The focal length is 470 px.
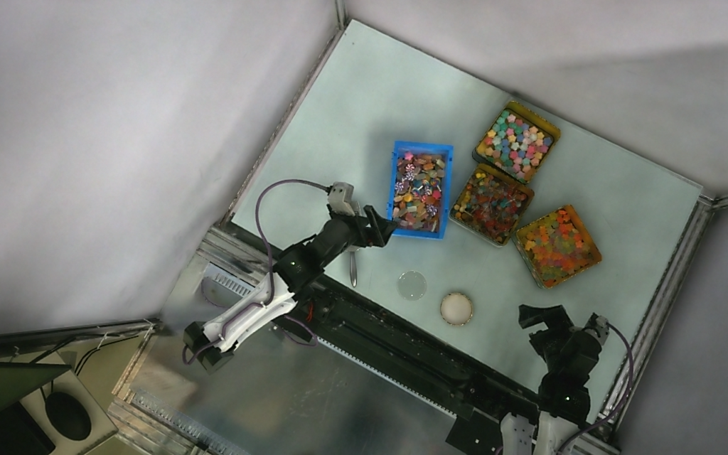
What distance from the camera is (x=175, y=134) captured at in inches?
36.90

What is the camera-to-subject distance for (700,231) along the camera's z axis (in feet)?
4.278

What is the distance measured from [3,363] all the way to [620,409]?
1.366 m

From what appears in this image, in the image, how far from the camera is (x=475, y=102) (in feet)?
4.358

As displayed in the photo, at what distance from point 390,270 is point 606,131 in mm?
703

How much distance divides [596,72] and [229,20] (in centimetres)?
81.5

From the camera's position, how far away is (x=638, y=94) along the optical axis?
107.5cm

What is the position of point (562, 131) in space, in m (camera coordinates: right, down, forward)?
(0.555, -0.269, 1.306)

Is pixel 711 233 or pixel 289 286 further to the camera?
pixel 711 233

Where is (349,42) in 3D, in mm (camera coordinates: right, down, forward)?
(-43, -542, 1369)

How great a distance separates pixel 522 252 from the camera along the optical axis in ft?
4.048

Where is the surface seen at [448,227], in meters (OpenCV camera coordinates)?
(0.232, 0.001, 1.285)

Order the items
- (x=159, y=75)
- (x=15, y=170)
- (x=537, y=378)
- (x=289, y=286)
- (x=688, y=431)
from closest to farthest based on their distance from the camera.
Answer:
(x=15, y=170)
(x=159, y=75)
(x=289, y=286)
(x=688, y=431)
(x=537, y=378)

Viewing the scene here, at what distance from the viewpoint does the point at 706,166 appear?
1197 mm

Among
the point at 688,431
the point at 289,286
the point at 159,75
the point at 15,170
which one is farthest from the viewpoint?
the point at 688,431

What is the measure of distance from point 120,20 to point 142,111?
0.571 feet

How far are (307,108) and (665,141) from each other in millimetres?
952

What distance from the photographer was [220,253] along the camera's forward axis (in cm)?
130.1

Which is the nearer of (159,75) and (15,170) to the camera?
(15,170)

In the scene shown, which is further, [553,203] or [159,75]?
[553,203]

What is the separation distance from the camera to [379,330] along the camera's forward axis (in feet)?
4.113

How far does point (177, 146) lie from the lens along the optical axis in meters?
0.964

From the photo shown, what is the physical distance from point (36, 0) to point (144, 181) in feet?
1.368
